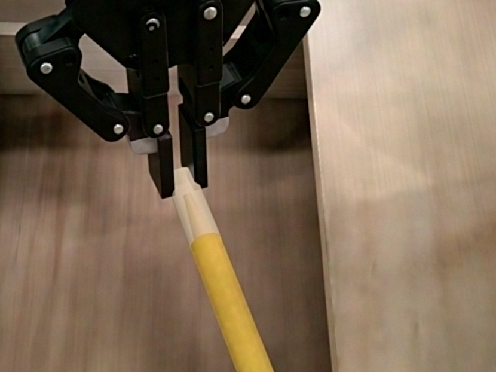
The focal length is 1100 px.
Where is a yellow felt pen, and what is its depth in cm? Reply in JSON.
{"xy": [231, 295], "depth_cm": 48.2}
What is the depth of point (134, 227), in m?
0.593
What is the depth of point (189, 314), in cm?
56.2
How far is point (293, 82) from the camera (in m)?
0.638
